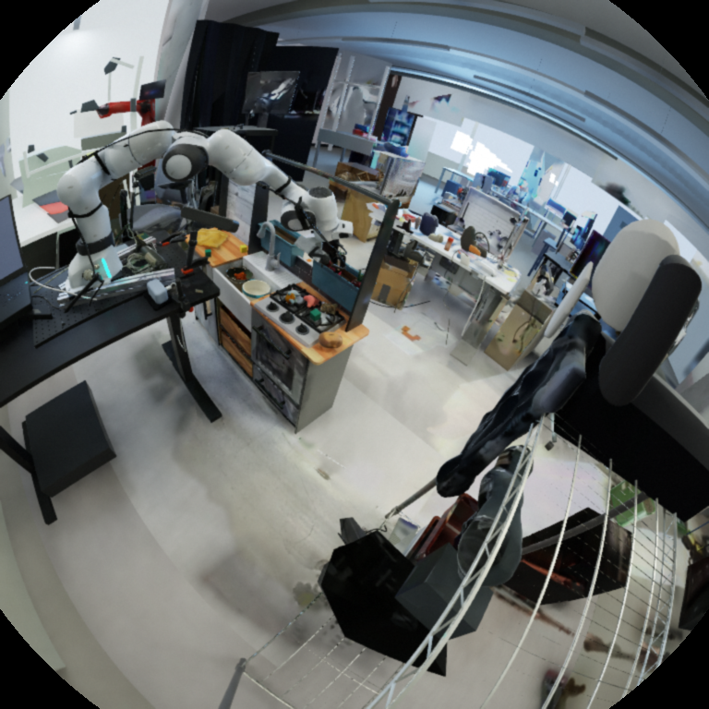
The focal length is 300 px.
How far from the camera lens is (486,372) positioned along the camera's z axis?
2.10m

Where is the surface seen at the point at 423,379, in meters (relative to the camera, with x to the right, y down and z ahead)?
(0.439, 0.162, 1.883)

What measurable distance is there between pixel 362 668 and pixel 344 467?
3.084 ft

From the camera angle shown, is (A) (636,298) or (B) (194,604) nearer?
(A) (636,298)

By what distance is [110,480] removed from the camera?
95.0 cm

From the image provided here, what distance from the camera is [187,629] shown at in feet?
2.16

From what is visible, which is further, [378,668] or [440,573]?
[378,668]

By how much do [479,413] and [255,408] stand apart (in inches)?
53.42

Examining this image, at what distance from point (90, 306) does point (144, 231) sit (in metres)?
1.07

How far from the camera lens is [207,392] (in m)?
1.43

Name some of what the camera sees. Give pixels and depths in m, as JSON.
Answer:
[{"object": "oven", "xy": [284, 374], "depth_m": 1.211}]

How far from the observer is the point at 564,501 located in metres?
1.43

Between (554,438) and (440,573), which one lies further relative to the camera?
(554,438)

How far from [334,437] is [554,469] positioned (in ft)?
4.86

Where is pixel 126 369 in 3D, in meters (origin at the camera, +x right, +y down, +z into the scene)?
(-1.289, 0.086, 1.356)

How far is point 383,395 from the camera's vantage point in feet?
5.63

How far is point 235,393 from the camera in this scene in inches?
58.00

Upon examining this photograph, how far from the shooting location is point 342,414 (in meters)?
1.55
